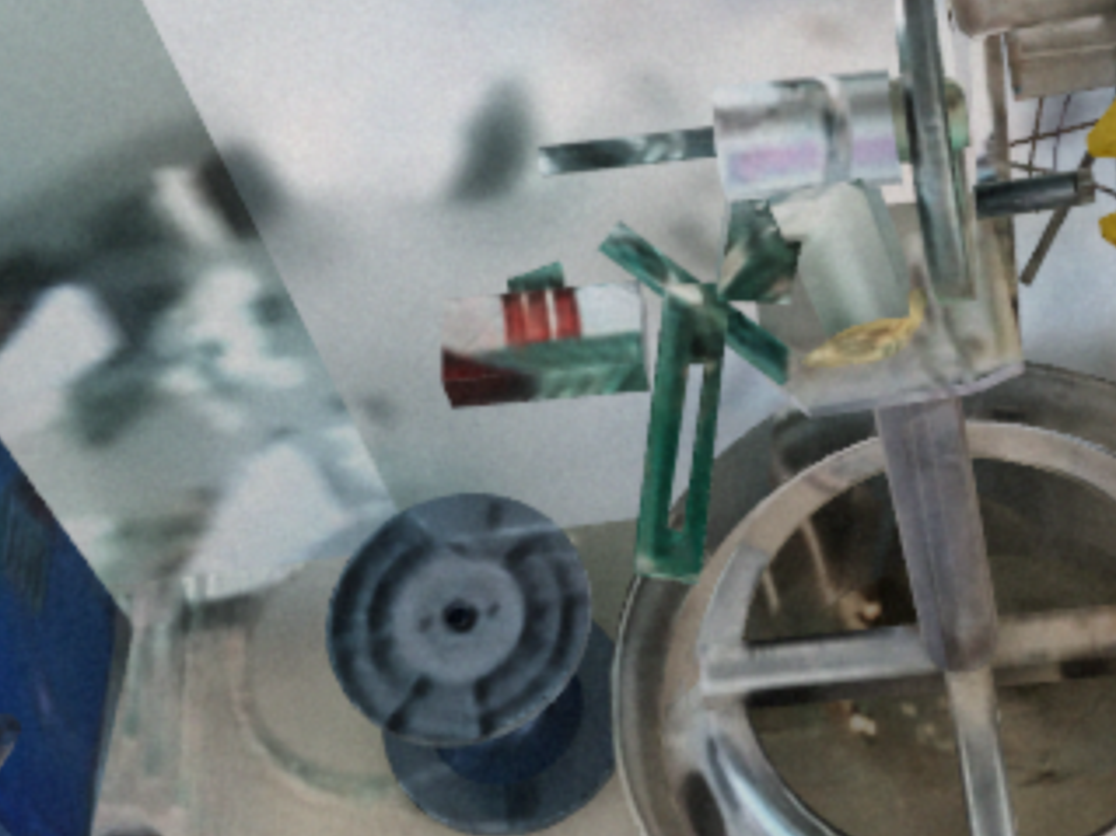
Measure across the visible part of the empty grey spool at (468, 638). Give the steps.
Actual size ≈ 34.4 cm
Opposite edges: (404, 510), (559, 821)
Size in the image = √((559 - 404)² + (821 - 510)²) = 347 px
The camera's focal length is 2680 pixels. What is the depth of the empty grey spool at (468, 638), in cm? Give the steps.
Distance = focal length · actual size / size in the image = 2680 · 34.4 / 347 = 265.7 cm
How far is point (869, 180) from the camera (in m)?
1.72
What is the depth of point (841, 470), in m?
2.45
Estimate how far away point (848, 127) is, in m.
1.70
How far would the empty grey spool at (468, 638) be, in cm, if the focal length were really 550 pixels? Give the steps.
Distance = focal length · actual size / size in the image = 550 · 34.4 / 347 = 54.5 cm
